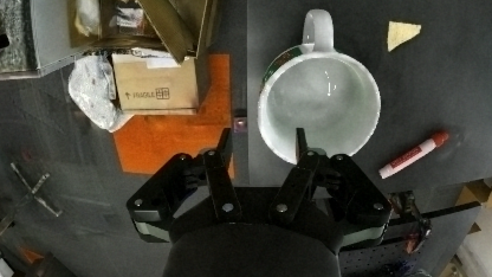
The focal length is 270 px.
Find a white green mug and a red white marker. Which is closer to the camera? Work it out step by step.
White green mug: pixel (337, 96), depth ≈ 32.8 cm
Red white marker: pixel (405, 162), depth ≈ 36.7 cm
Depths: 32.8 < 36.7
Answer: white green mug
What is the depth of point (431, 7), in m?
0.30
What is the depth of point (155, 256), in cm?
153.8
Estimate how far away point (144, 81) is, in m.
0.83
